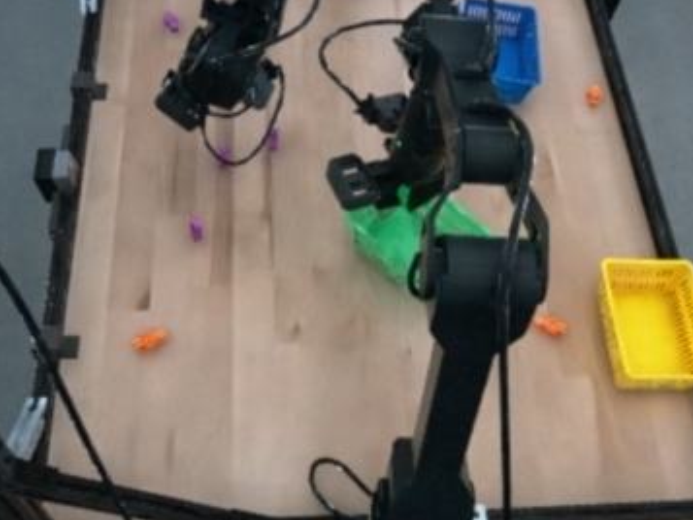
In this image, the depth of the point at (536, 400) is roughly 94.6 cm.
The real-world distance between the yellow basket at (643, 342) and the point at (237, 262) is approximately 49.5 cm.
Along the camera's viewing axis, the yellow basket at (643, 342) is 99.6 cm out.
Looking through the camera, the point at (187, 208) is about 104.1 cm away.
